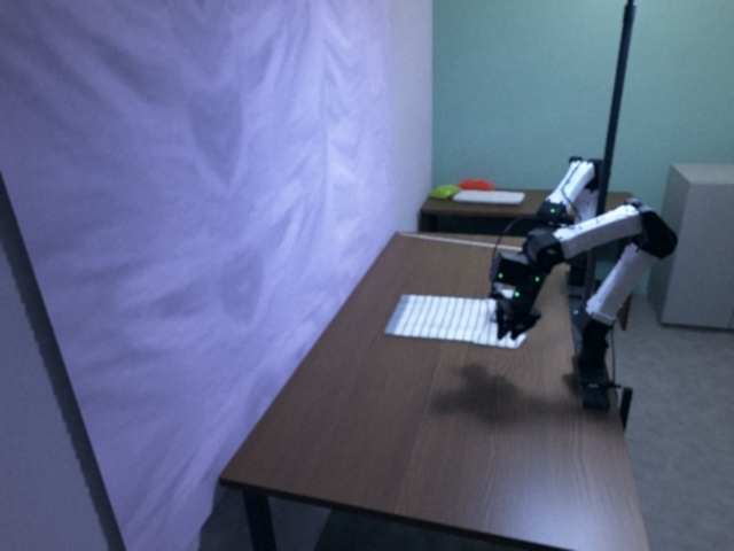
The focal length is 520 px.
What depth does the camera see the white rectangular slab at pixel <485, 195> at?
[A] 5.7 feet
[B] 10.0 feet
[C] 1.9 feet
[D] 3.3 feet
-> B
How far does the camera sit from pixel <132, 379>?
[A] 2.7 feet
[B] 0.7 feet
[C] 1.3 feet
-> A
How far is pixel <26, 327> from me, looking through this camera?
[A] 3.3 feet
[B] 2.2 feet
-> B
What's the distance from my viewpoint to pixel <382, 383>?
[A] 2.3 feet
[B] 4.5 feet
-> B
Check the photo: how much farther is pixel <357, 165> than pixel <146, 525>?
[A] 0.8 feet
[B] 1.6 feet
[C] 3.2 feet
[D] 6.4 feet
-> C
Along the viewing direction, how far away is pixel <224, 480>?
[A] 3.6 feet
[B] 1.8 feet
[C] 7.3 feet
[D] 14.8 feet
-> A
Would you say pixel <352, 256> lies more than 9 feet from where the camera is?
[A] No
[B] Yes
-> A
